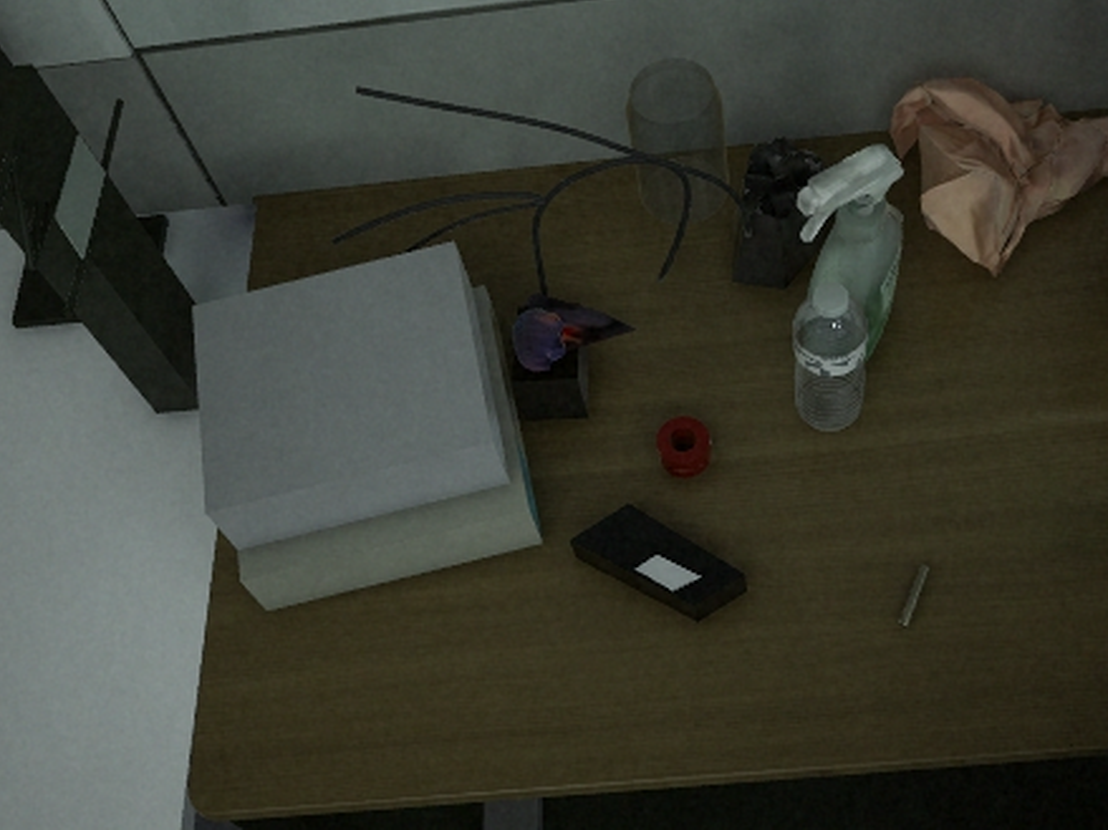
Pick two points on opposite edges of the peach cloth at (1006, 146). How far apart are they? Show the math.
Real span ≈ 17.0 cm
Opposite edges: (950, 78), (1059, 211)
Span in pixels = √((1059 − 950)² + (211 − 78)²) = 172 px
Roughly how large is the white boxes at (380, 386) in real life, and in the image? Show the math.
Real span ≈ 25.2 cm
Opposite edges: (199, 431), (486, 361)
Span in pixels = √((486 − 199)² + (431 − 361)²) = 295 px
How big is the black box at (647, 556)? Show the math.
Real span ≈ 13.4 cm
Opposite edges: (593, 524), (726, 604)
Span in pixels = √((726 − 593)² + (604 − 524)²) = 155 px
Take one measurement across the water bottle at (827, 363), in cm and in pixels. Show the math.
Real span ≈ 5.6 cm
Opposite edges: (795, 363), (862, 363)
Span in pixels = 862 − 795 = 67 px
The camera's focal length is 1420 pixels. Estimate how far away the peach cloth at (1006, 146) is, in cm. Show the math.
Depth = focal length × real span / span in pixels = 1420 × 17.0 / 172 = 140.3 cm
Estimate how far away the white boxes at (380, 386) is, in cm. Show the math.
Depth = focal length × real span / span in pixels = 1420 × 25.2 / 295 = 121.3 cm
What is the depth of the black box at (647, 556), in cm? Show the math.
Depth = focal length × real span / span in pixels = 1420 × 13.4 / 155 = 122.8 cm
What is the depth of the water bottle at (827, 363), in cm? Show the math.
Depth = focal length × real span / span in pixels = 1420 × 5.6 / 67 = 118.7 cm
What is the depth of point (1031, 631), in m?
1.182
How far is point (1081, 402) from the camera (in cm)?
128.3
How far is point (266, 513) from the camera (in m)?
1.197
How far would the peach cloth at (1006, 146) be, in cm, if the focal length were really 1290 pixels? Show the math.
Depth = focal length × real span / span in pixels = 1290 × 17.0 / 172 = 127.5 cm
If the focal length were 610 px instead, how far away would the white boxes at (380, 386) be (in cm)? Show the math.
Depth = focal length × real span / span in pixels = 610 × 25.2 / 295 = 52.1 cm
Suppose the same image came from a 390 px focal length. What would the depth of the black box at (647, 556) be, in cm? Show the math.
Depth = focal length × real span / span in pixels = 390 × 13.4 / 155 = 33.7 cm
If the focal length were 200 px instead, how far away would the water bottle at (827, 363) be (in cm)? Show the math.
Depth = focal length × real span / span in pixels = 200 × 5.6 / 67 = 16.7 cm
